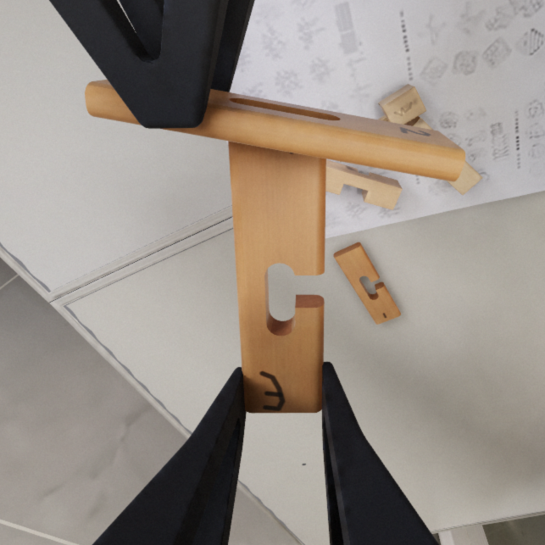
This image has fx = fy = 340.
* **the slotted wooden bar at (384, 149) camera depth:** 74 mm.
* **the slotted wood stick at (377, 303) camera depth:** 330 mm.
* **the surface at (247, 380) camera depth:** 122 mm.
* **the notched wood stick at (286, 191) camera depth:** 93 mm.
